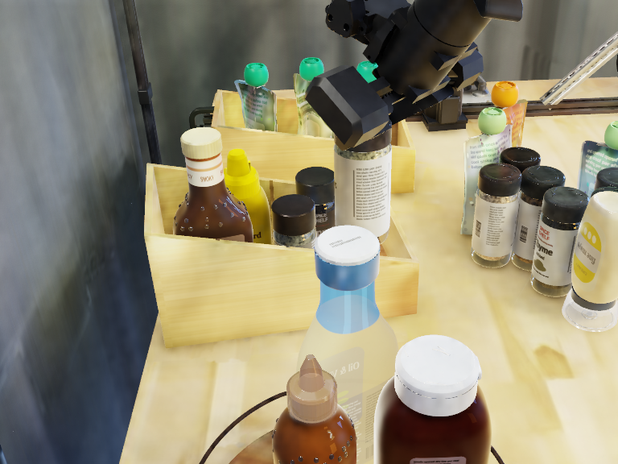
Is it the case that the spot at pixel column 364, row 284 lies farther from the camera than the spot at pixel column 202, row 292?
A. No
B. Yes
A.
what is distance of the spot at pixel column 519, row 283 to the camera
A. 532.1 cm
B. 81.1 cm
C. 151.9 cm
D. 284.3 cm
B.
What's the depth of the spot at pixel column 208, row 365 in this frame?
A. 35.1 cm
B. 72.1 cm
B.
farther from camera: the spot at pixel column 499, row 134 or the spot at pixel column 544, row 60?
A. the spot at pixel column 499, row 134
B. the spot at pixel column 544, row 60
B.
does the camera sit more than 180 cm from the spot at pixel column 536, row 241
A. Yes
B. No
B.
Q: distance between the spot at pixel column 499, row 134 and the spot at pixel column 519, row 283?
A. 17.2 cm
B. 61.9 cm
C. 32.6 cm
A.
